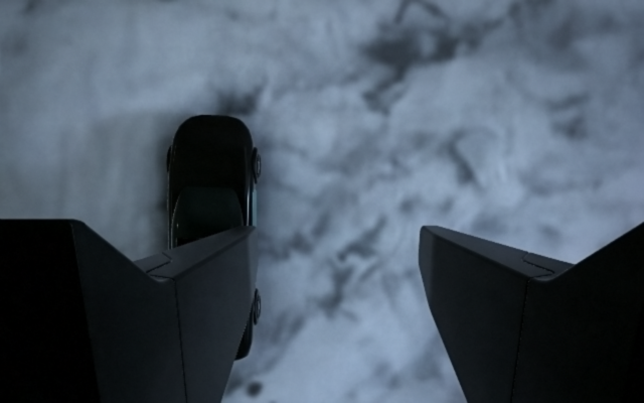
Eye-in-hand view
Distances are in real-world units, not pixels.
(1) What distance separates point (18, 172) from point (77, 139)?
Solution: About 0.022 m
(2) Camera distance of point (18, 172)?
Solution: About 0.146 m
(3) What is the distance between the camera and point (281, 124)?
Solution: About 0.145 m
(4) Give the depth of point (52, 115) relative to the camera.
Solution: About 0.145 m
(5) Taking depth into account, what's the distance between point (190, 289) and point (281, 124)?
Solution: About 0.083 m
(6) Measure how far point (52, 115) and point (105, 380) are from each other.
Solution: About 0.122 m
